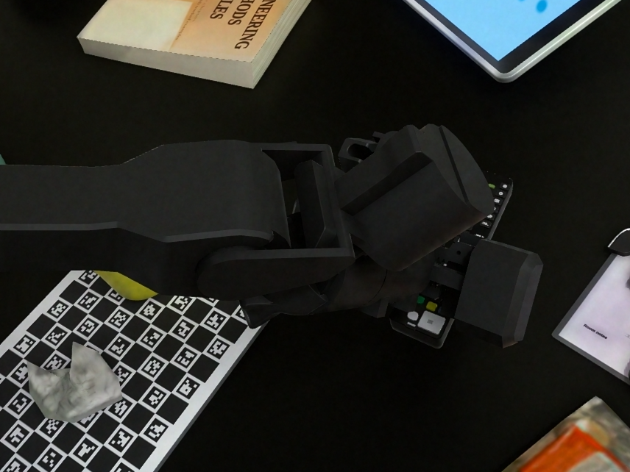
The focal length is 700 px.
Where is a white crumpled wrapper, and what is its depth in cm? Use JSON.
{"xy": [76, 403], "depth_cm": 57.9}
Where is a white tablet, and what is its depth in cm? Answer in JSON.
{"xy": [519, 9], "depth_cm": 77.5}
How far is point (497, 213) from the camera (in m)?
0.575
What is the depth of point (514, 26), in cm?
76.4
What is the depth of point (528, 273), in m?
0.433
